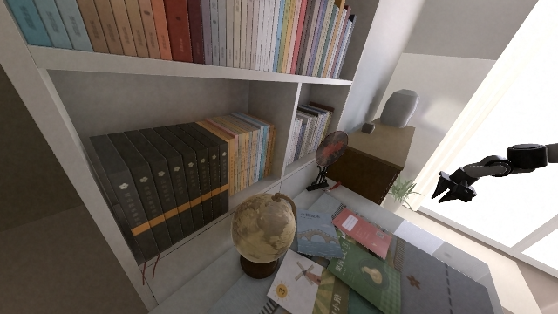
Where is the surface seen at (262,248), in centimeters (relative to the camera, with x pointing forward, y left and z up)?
(41.4, 4.1, -23.0)

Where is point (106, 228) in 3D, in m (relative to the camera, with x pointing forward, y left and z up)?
(0.273, 0.287, -0.119)

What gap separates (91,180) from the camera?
23.4 centimetres

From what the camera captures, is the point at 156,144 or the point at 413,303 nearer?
the point at 156,144

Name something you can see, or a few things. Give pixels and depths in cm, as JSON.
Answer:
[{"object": "grey patterned desk mat", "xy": [420, 285], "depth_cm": 58.1}, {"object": "yellow globe", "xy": [257, 235], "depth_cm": 41.4}, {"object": "pink book", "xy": [372, 234], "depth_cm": 73.5}, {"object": "shelved book", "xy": [192, 172], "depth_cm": 34.9}, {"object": "green book", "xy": [378, 276], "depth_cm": 56.9}, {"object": "windmill book", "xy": [298, 292], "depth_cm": 50.5}]

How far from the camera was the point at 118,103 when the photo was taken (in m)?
0.386

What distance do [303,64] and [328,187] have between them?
72.1 cm

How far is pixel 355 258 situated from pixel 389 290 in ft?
0.400

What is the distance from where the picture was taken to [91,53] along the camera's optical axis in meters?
0.188

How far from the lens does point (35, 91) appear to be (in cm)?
17.1

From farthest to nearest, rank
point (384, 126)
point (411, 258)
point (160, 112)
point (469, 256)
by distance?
1. point (384, 126)
2. point (469, 256)
3. point (411, 258)
4. point (160, 112)

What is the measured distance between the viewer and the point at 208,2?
26.2 cm

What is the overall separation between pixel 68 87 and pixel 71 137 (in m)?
0.229

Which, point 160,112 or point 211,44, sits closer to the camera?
point 211,44

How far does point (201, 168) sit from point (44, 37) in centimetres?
25.6

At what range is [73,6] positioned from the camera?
174 millimetres

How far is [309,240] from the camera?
648 millimetres

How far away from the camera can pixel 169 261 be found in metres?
0.409
